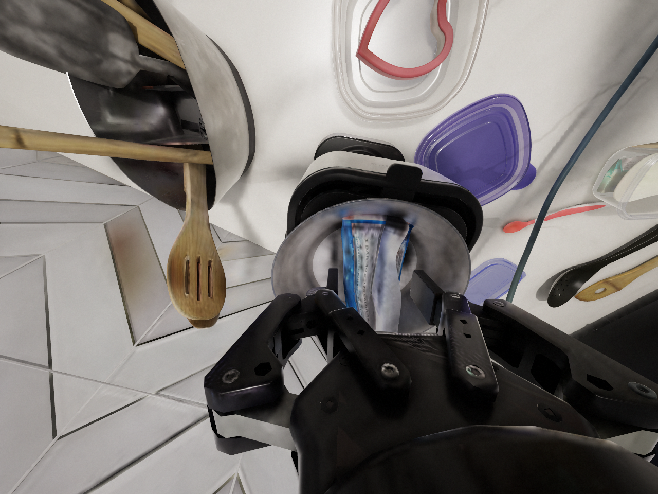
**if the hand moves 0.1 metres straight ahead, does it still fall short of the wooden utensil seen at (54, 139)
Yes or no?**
No.

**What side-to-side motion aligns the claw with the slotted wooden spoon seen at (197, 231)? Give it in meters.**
0.183 metres to the left.

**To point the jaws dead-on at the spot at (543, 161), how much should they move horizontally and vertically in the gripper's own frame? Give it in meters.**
0.312 metres to the right, 0.101 metres up.

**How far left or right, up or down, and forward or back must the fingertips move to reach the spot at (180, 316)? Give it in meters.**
0.234 metres to the left, 0.101 metres down, 0.089 metres forward.

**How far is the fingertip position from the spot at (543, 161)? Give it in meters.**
0.410 metres.

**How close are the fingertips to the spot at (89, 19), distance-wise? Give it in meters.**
0.306 metres.

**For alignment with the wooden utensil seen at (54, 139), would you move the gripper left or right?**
Left.

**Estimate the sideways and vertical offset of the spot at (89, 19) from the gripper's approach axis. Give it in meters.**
0.228 metres to the left, 0.195 metres up.

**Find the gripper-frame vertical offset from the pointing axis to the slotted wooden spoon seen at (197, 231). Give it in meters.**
0.018 metres up.

